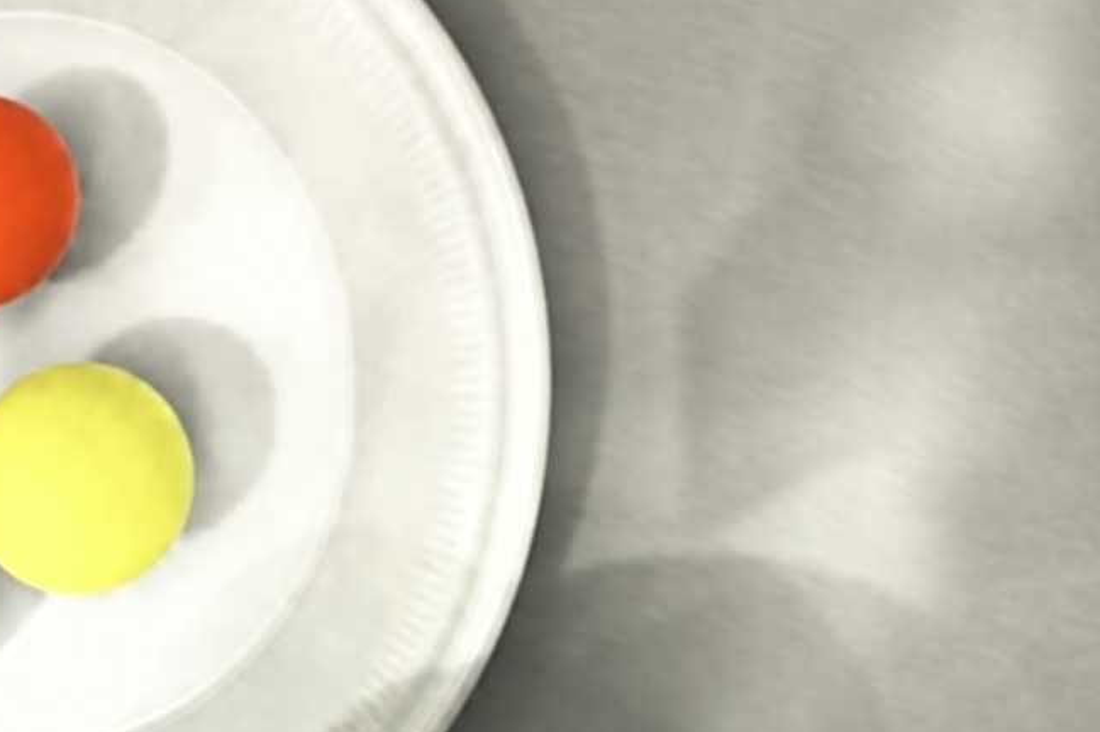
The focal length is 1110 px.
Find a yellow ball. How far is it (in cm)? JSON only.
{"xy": [80, 517], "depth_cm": 16.9}
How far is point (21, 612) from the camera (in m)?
0.213
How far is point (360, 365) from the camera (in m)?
0.200
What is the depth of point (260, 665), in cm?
21.1
